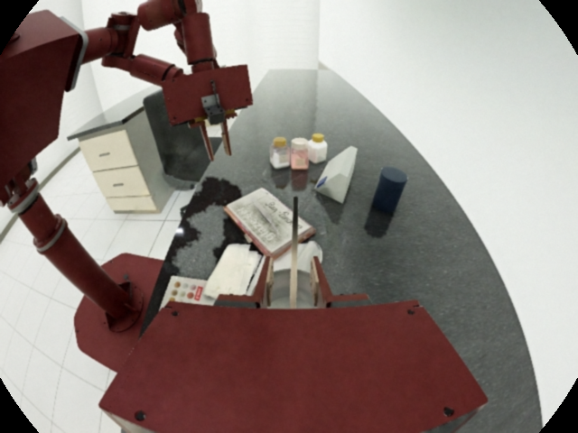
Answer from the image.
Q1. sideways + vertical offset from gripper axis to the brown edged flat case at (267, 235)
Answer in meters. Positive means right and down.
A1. (-0.04, 0.03)

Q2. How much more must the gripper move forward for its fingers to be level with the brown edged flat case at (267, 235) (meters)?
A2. 0.17

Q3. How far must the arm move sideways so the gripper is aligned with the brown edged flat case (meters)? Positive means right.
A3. -0.04

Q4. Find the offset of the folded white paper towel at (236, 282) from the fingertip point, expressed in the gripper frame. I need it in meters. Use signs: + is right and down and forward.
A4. (-0.07, 0.07, 0.09)

